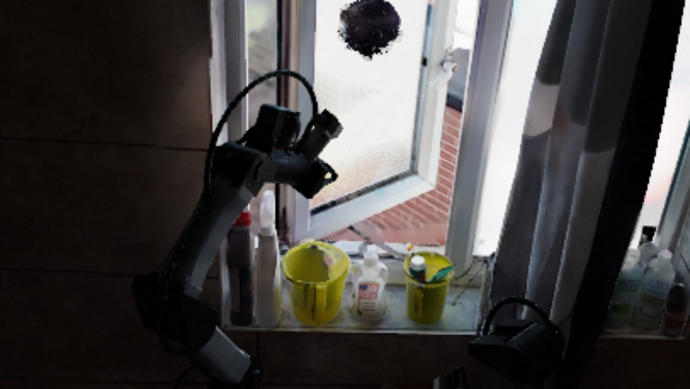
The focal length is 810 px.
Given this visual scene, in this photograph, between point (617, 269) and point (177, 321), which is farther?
point (617, 269)

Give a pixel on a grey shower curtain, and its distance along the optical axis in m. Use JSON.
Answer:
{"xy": [571, 250], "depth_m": 1.360}

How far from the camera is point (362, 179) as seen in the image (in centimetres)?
202.5

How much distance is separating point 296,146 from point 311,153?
30mm

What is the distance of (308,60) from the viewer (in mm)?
1668

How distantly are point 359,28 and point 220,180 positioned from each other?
1.347 ft

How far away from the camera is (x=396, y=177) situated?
2.094 m

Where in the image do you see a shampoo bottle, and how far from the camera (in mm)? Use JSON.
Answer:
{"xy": [643, 316], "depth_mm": 1766}

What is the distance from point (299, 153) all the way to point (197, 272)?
29.0 centimetres

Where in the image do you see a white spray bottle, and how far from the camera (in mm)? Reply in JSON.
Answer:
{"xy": [269, 270], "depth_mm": 1687}

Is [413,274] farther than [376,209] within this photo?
No

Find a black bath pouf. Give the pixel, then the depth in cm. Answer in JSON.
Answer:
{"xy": [376, 22], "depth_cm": 146.8}

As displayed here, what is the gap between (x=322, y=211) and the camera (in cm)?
196.0

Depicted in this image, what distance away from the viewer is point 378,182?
2.066m

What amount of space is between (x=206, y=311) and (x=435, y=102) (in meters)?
0.953

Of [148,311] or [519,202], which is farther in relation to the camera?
[519,202]

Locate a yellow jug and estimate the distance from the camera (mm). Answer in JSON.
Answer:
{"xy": [318, 296], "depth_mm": 1692}

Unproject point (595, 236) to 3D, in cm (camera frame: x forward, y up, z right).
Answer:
(138.8, -7.6, 44.1)

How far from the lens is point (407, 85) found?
196.2cm

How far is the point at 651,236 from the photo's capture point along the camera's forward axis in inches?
70.12

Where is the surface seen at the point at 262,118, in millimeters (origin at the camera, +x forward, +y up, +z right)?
(1313, 123, -130)

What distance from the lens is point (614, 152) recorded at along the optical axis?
125.9cm
